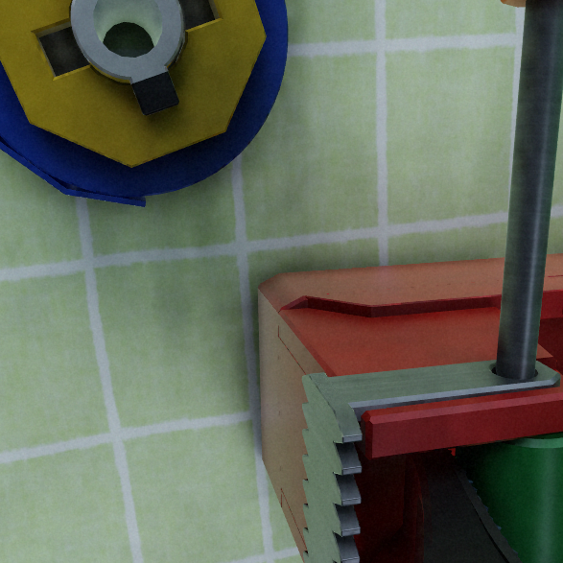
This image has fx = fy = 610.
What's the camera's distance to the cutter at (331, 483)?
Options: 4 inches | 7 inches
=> 4 inches
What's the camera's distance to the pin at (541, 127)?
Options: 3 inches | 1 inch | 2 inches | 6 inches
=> 3 inches
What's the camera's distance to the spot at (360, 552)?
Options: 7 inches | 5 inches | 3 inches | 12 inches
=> 5 inches
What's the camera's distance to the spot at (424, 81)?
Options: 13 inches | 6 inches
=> 6 inches
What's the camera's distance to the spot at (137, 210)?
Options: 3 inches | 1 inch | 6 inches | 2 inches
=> 6 inches
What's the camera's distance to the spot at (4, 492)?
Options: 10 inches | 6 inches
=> 6 inches
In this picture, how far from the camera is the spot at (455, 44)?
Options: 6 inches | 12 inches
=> 6 inches
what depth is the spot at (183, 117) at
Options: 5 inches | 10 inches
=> 5 inches
